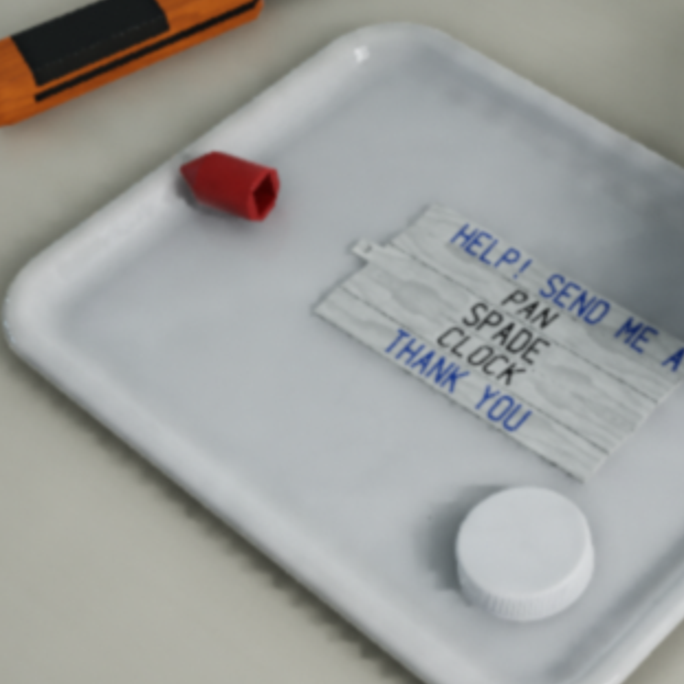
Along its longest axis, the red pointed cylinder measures 1.4 in.
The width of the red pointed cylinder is 0.8 in.
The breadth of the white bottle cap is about 1.5 in.
